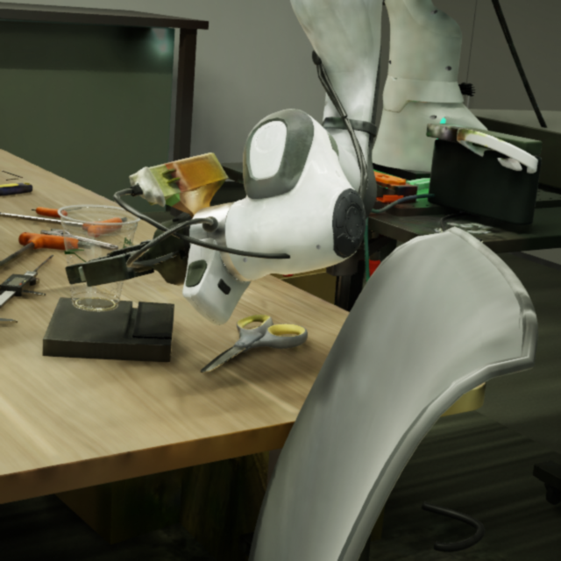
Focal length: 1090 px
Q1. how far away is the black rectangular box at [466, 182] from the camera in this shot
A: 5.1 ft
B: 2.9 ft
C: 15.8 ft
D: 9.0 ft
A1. A: 5.1 ft

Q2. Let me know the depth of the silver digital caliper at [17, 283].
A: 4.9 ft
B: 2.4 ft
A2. A: 4.9 ft

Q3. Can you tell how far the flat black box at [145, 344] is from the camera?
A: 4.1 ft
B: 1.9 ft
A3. A: 4.1 ft

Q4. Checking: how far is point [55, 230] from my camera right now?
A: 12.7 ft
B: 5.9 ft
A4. B: 5.9 ft

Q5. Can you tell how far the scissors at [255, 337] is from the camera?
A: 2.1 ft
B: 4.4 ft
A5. B: 4.4 ft

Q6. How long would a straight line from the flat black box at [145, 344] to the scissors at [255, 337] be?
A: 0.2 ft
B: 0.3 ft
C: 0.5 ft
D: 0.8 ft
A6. C: 0.5 ft

